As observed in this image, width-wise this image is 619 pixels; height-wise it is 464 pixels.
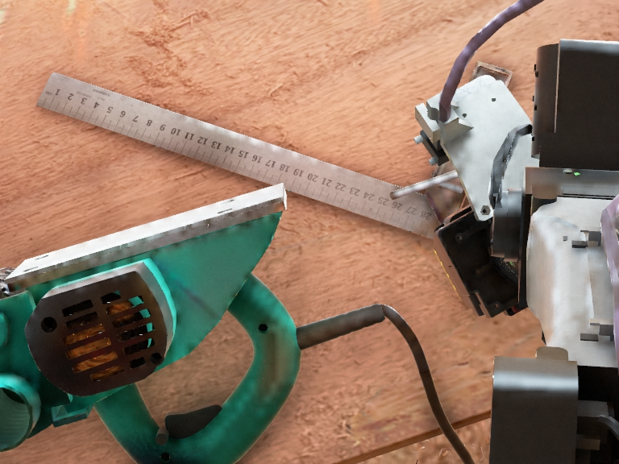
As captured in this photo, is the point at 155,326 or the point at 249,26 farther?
the point at 249,26

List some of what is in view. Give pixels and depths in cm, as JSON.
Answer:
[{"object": "green electric planer", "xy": [184, 261], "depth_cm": 91.3}]

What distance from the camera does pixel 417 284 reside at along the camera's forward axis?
1.016m

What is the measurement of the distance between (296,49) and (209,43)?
0.060 meters

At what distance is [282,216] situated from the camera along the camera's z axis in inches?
41.01

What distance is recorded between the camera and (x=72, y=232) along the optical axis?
3.444ft

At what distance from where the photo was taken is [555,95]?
0.820 meters

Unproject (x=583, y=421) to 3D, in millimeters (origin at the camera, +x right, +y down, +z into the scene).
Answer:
(94, 65, 540)

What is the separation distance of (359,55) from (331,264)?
0.502ft

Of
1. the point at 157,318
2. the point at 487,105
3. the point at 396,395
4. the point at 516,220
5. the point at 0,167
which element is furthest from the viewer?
the point at 0,167

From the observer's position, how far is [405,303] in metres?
1.011

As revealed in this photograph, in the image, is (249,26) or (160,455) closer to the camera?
(160,455)

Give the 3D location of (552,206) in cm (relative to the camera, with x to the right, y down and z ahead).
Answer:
(11.0, -1.1, 71.2)

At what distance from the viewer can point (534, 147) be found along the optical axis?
2.733ft

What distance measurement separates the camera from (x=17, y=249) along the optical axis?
104.8 centimetres

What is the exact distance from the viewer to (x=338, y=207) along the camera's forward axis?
3.394 ft

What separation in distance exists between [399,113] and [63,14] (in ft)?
0.817

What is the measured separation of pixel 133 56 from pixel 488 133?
0.969 feet
